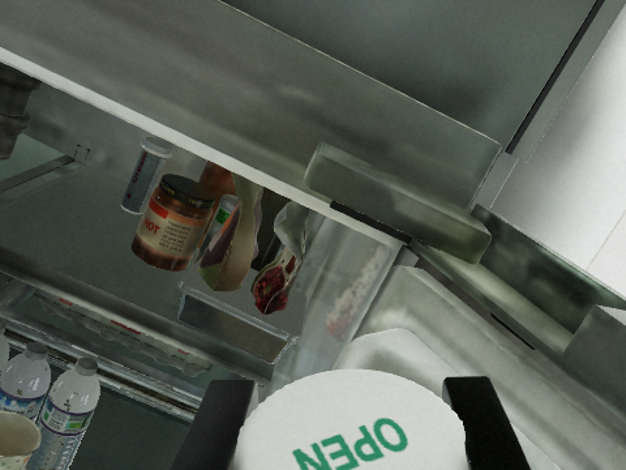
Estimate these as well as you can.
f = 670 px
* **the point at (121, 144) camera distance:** 1123 mm
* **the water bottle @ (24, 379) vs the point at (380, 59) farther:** The water bottle @ (24, 379)
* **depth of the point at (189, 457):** 82 mm
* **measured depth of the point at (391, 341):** 397 mm
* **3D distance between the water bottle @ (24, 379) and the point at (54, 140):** 418 mm
